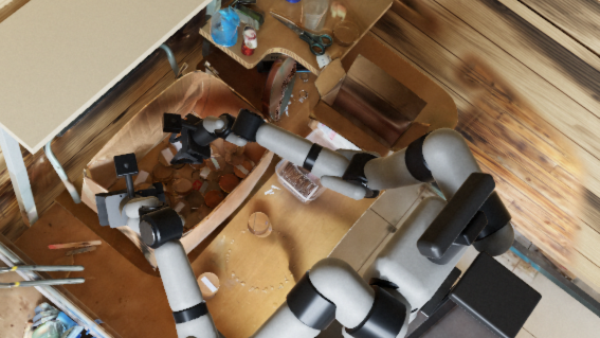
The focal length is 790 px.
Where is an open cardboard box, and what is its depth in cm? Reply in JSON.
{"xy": [395, 107], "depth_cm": 188.5}
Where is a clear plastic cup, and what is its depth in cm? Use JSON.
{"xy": [309, 10], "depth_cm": 192.2}
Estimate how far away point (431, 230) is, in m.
1.226
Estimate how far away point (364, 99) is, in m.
1.934
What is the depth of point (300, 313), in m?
1.300
